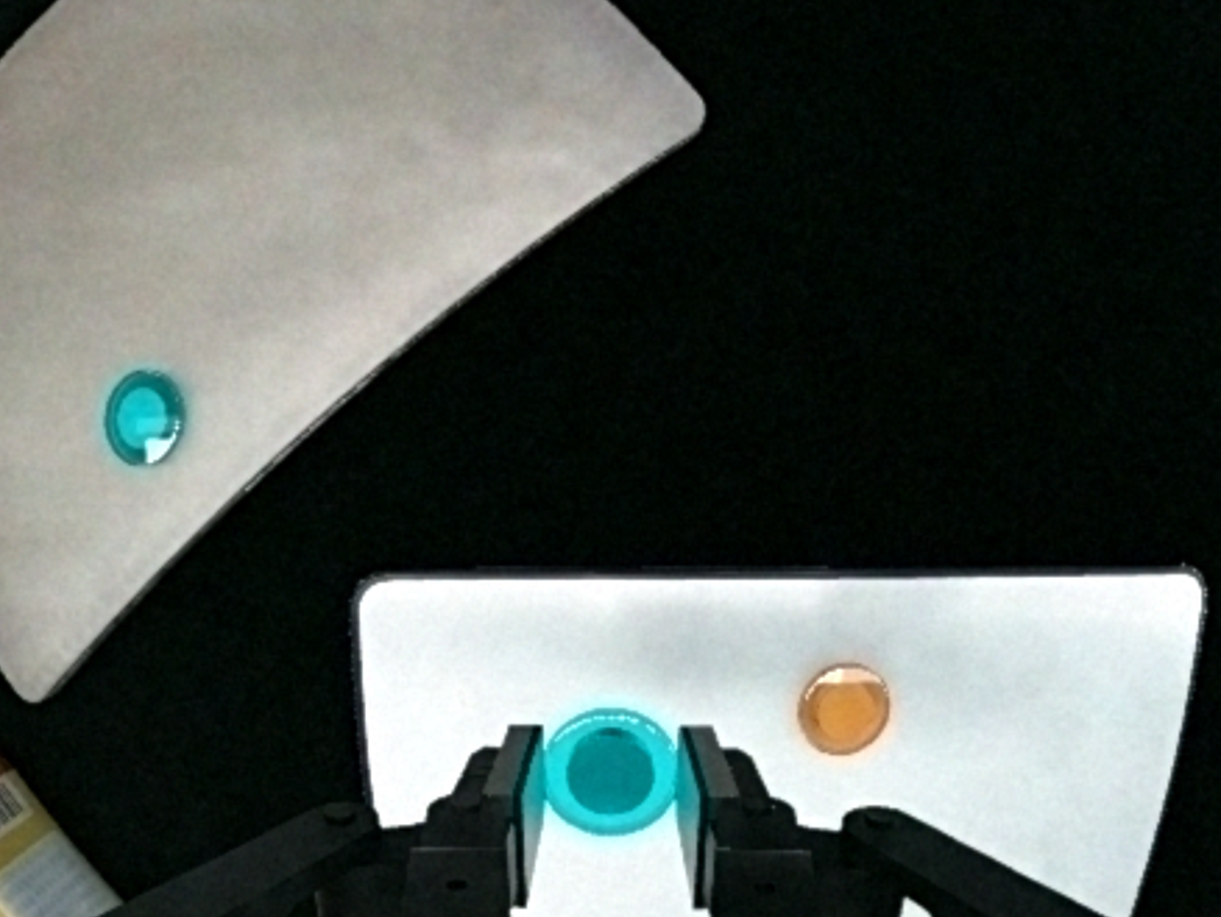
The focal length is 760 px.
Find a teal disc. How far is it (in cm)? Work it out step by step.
Location: (609, 751)
Endpoints: (544, 772), (677, 772)
Size in the image = 677 − 544 = 133 px
Actual size ≈ 2.7 cm
Depth = focal length × actual size / size in the image = 760 × 2.7 / 133 = 15.4 cm
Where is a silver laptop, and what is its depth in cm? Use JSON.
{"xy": [355, 135], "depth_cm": 19.2}
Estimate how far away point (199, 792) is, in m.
0.24
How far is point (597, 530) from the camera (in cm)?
22.2
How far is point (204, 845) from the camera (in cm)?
24.2
